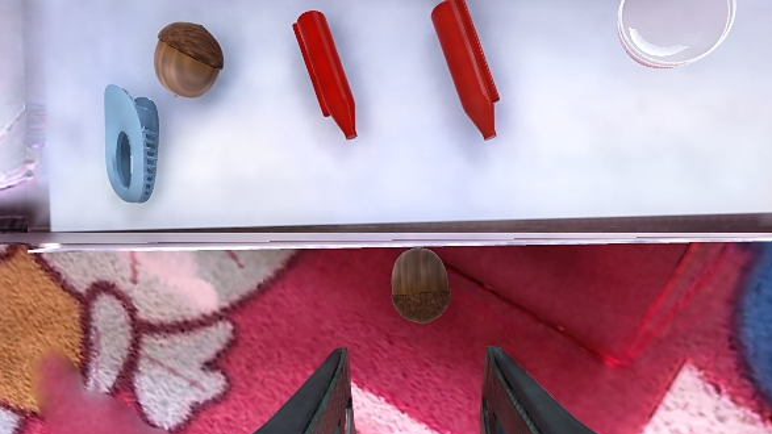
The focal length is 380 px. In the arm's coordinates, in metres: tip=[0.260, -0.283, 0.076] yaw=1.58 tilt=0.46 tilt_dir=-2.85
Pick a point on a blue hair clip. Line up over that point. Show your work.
Blue hair clip: at (124, 150)
Spot straight below the gripper: (424, 338)
Gap right in the picture ≈ -0.102 m
Gap up in the picture ≈ 0.064 m
Picture right, in the arm's axes = (cos(yaw), sin(yaw)) = (cos(1.58), sin(1.58)) = (-0.009, 1.000)
Picture up, in the arm's axes = (-sin(yaw), cos(yaw)) = (-1.000, -0.009)
Move = gap right × picture right + gap up × picture up = -0.102 × (-0.009, 1.000) + 0.064 × (-1.000, -0.009) = (-0.063, -0.103) m
Goal = tip + move = (0.260, -0.283) + (-0.063, -0.103) = (0.197, -0.386) m
Distance to move = √((-0.063)² + (-0.103)²) = 0.121 m
Lined up to begin with (within 0.02 m)? 0.121 ≥ 0.02, so no
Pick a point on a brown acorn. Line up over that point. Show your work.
Brown acorn: at (414, 297)
Spot straight below the gripper: (424, 338)
Gap right in the picture ≈ -0.001 m
Gap up in the picture ≈ 0.017 m
Picture right, in the arm's axes = (cos(yaw), sin(yaw)) = (cos(1.58), sin(1.58)) = (-0.009, 1.000)
Picture up, in the arm's axes = (-sin(yaw), cos(yaw)) = (-1.000, -0.009)
Move = gap right × picture right + gap up × picture up = -0.001 × (-0.009, 1.000) + 0.017 × (-1.000, -0.009) = (-0.017, -0.001) m
Goal = tip + move = (0.260, -0.283) + (-0.017, -0.001) = (0.243, -0.284) m
Distance to move = √((-0.017)² + (-0.001)²) = 0.017 m
Lined up to begin with (within 0.02 m)? 0.017 < 0.02, so yes
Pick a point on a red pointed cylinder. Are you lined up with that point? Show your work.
Red pointed cylinder: at (311, 36)
Spot straight below the gripper: (424, 338)
Gap right in the picture ≈ -0.033 m
Gap up in the picture ≈ 0.096 m
Picture right, in the arm's axes = (cos(yaw), sin(yaw)) = (cos(1.58), sin(1.58)) = (-0.009, 1.000)
Picture up, in the arm's axes = (-sin(yaw), cos(yaw)) = (-1.000, -0.009)
Move = gap right × picture right + gap up × picture up = -0.033 × (-0.009, 1.000) + 0.096 × (-1.000, -0.009) = (-0.096, -0.034) m
Goal = tip + move = (0.260, -0.283) + (-0.096, -0.034) = (0.164, -0.317) m
Distance to move = √((-0.096)² + (-0.034)²) = 0.102 m
Lined up (within 0.02 m)? 0.102 ≥ 0.02, so no
